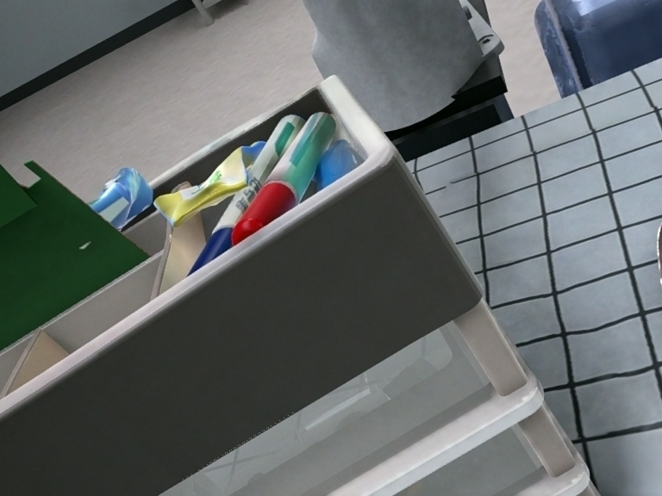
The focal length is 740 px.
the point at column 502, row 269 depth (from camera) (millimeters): 512
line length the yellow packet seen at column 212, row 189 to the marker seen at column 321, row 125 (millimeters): 69
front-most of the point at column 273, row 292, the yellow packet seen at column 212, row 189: point at column 273, row 292
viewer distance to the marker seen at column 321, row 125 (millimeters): 326
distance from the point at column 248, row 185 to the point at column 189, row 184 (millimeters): 87
